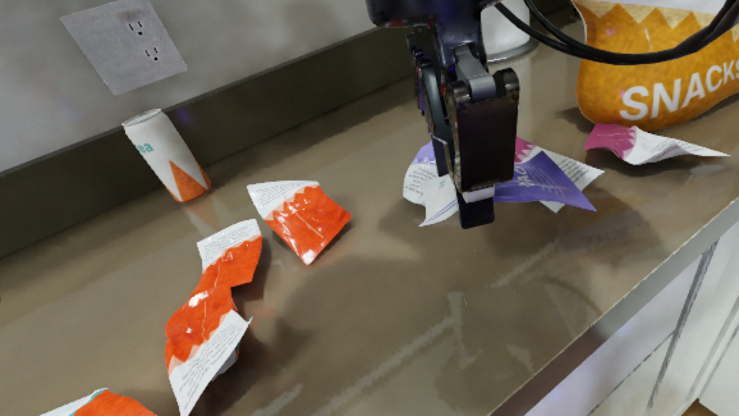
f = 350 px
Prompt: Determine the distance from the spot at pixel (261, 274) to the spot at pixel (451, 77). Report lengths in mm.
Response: 275 mm

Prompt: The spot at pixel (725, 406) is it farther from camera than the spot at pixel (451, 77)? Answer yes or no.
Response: Yes

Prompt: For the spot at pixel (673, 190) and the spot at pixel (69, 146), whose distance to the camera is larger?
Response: The spot at pixel (69, 146)

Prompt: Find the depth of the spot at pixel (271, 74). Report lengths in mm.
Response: 635 mm

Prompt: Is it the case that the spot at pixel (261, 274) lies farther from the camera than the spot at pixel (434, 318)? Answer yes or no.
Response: Yes

